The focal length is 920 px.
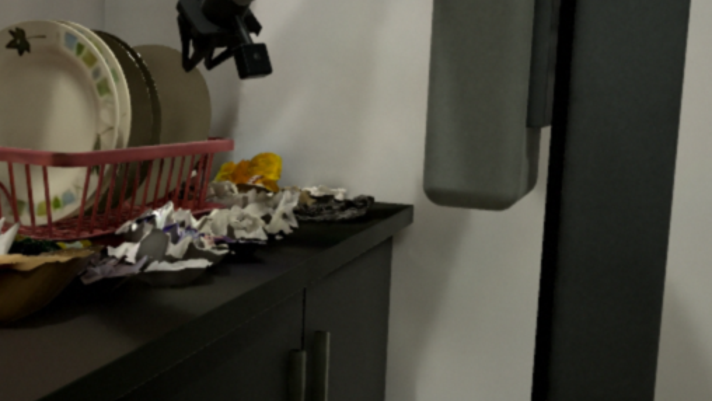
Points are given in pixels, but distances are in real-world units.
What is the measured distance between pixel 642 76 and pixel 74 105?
0.657 metres

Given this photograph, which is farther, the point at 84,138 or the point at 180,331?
the point at 84,138

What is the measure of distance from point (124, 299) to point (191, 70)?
529 mm

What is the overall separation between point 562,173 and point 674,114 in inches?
4.45

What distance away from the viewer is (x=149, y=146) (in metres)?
1.108

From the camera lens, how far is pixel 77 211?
1100 millimetres

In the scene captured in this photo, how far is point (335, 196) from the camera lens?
1563 mm

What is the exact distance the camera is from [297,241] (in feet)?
3.868

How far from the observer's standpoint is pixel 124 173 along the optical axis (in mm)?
1142

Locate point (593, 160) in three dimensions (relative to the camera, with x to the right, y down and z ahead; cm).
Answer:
(21.9, -3.7, 84.9)

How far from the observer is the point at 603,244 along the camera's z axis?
2.805 ft

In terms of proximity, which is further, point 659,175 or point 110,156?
point 110,156

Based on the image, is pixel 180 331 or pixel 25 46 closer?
pixel 180 331

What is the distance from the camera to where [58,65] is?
43.72 inches

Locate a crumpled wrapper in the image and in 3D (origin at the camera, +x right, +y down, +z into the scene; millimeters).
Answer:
(114, 274), at (-232, 71, 885)

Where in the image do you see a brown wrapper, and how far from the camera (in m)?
(48,281), 0.765 m

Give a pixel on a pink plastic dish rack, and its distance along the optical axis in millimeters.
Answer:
(41, 160), 989 millimeters

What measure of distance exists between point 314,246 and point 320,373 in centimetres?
17.8

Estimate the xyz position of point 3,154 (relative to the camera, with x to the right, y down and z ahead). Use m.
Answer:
(-0.386, -0.050, 1.011)

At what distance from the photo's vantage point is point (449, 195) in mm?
863
